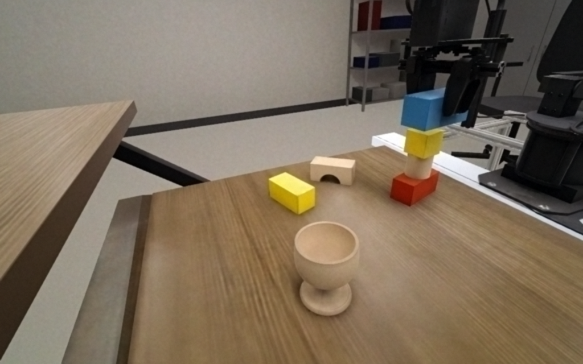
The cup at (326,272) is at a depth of 0.181 metres.
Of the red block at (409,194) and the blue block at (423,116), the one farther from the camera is the red block.
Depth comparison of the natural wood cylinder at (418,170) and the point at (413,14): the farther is the natural wood cylinder at (418,170).
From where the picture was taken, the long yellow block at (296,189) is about 0.326 metres away.
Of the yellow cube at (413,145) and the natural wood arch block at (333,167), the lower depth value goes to the yellow cube.
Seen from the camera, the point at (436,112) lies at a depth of 0.250 metres.
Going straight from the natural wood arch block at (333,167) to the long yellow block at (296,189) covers 0.082 metres.
